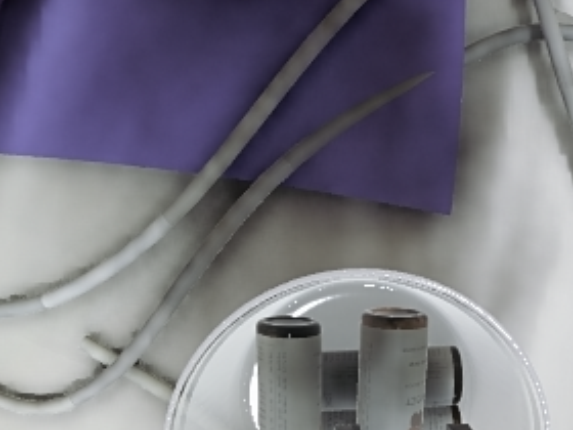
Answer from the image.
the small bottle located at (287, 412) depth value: 17.3 cm.
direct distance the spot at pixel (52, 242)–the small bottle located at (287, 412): 13.9 cm.
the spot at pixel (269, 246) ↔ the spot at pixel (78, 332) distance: 9.9 cm.
